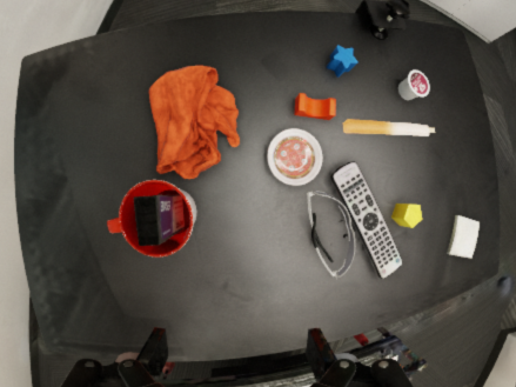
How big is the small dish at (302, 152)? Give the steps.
Physical size ~ 8.6 cm
Opposite edges: (275, 176), (314, 137)
Size in the image = sqrt((314 - 275)**2 + (176 - 137)**2) = 55 px
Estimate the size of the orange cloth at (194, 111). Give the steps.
Physical size ~ 15.9 cm
Opposite edges: (190, 66), (200, 171)
Size in the image = sqrt((200 - 190)**2 + (171 - 66)**2) = 105 px
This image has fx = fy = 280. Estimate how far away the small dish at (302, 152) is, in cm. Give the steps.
Distance = focal length * physical size / size in the image = 280 * 8.6 / 55 = 43.8 cm
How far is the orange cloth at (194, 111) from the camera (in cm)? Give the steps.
Distance = focal length * physical size / size in the image = 280 * 15.9 / 105 = 42.4 cm
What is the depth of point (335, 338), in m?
0.41
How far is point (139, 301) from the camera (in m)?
0.40
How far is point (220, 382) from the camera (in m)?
0.42
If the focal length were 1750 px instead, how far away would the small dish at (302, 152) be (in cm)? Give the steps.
Distance = focal length * physical size / size in the image = 1750 * 8.6 / 55 = 273.6 cm
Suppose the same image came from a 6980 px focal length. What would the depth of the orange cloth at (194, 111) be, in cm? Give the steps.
Distance = focal length * physical size / size in the image = 6980 * 15.9 / 105 = 1057.0 cm
